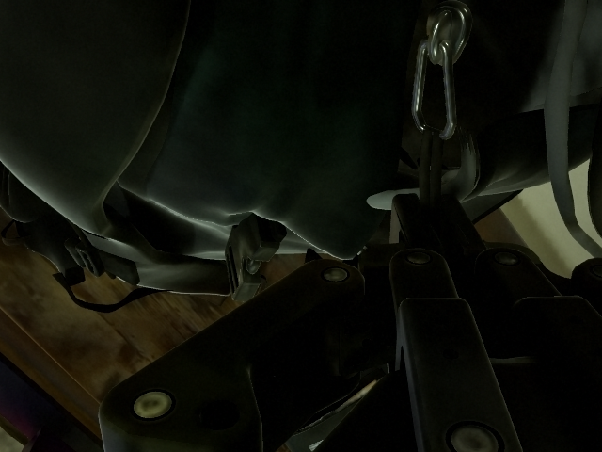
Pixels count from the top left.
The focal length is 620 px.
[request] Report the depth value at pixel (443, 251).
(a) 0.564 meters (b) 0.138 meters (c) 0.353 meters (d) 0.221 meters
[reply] b
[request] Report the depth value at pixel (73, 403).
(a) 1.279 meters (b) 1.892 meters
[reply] a
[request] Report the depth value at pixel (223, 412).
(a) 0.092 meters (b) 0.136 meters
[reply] a
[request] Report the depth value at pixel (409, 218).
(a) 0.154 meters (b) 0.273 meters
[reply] a
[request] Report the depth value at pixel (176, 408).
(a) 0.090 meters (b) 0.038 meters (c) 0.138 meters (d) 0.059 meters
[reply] a
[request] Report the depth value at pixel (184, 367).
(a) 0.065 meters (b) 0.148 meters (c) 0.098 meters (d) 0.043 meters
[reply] c
